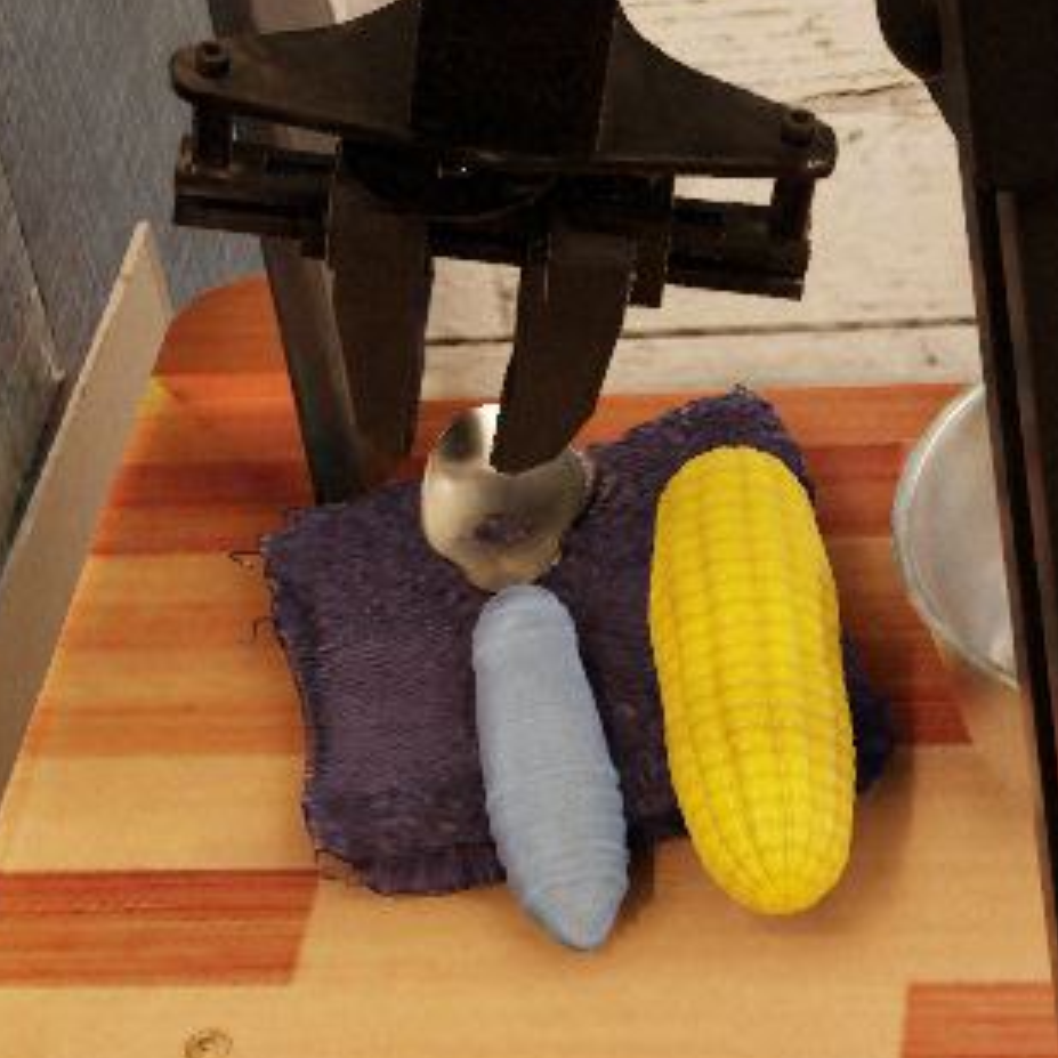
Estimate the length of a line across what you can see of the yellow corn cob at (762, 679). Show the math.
Actual size: about 3.1 cm
Edges: (661, 691), (841, 670)
Size in pixels = sqrt((841 - 661)^2 + (691 - 670)^2) = 181 px
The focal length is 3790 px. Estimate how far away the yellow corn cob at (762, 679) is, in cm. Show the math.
Depth = focal length * actual size / size in pixels = 3790 * 3.1 / 181 = 64.9 cm
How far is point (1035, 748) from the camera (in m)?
0.256
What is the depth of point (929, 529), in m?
0.662
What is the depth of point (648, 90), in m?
0.574
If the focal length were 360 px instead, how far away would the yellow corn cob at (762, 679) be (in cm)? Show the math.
Depth = focal length * actual size / size in pixels = 360 * 3.1 / 181 = 6.2 cm
